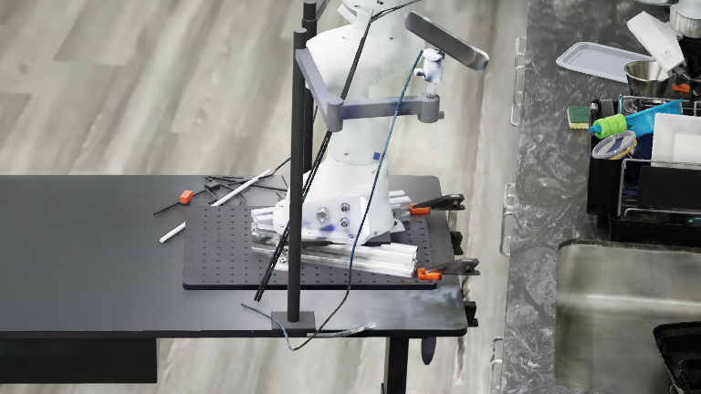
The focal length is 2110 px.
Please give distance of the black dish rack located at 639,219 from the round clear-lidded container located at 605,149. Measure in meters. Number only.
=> 0.16
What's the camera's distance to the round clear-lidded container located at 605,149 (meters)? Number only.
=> 3.88
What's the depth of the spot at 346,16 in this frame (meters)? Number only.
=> 4.01
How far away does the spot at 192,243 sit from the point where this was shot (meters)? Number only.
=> 3.89
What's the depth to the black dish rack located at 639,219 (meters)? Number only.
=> 3.94
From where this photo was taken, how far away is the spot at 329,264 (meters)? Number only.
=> 3.82
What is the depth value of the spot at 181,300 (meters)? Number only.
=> 3.73
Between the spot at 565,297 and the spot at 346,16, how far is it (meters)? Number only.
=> 0.67
